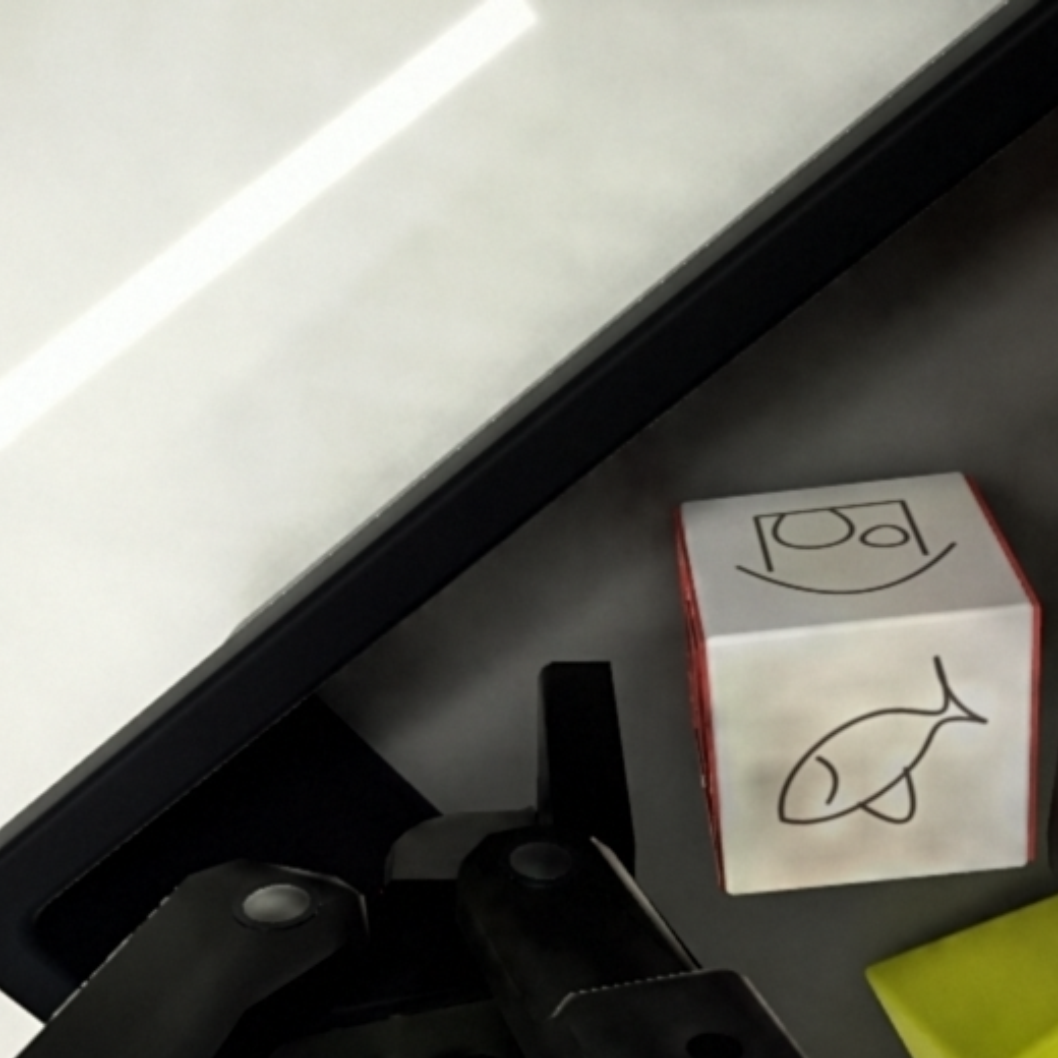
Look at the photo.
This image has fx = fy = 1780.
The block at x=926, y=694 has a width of 0.033 m.
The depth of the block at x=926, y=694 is 0.161 m.
